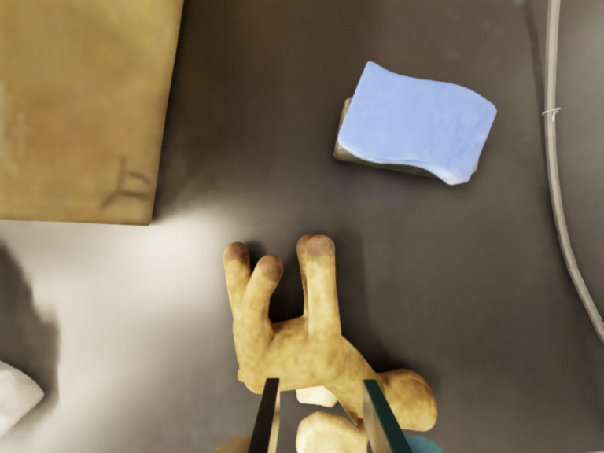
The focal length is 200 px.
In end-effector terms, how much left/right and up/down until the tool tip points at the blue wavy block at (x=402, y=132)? right: 7.0 centimeters / up: 16.2 centimeters
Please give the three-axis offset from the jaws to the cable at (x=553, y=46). right: 20.6 centimeters / up: 24.4 centimeters / forward: 5.7 centimeters
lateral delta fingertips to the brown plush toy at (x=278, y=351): left: 2.8 centimeters
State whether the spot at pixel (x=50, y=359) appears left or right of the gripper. left
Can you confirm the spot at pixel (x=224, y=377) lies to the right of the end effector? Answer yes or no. no
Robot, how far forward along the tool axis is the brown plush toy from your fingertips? 5.3 centimeters
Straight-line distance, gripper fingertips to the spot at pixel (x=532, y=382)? 25.5 centimeters
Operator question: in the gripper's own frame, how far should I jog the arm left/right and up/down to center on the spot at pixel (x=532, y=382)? right: 22.3 centimeters / down: 6.7 centimeters
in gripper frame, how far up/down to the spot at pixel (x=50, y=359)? down: 4.6 centimeters
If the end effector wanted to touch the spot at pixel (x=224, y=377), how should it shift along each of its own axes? left: 8.8 centimeters / down: 6.3 centimeters / forward: 10.5 centimeters
